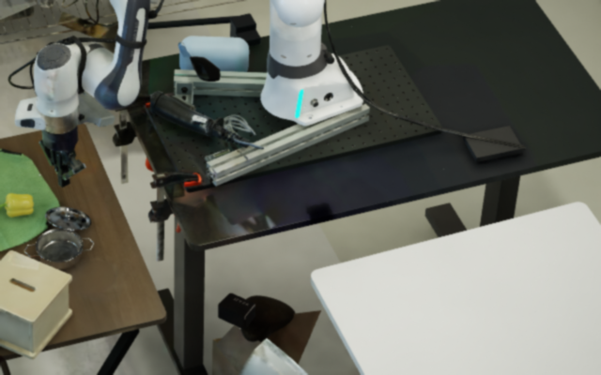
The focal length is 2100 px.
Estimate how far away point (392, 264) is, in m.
4.407
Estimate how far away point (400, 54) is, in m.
4.830
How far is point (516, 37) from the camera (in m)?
4.897
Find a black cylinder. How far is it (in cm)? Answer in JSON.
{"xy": [159, 102], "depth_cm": 458.4}
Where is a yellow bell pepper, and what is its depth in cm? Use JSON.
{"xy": [15, 205], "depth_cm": 446.1}
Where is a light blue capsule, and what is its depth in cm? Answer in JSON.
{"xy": [191, 52], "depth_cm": 467.5}
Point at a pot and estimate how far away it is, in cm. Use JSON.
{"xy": [54, 248], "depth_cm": 443.1}
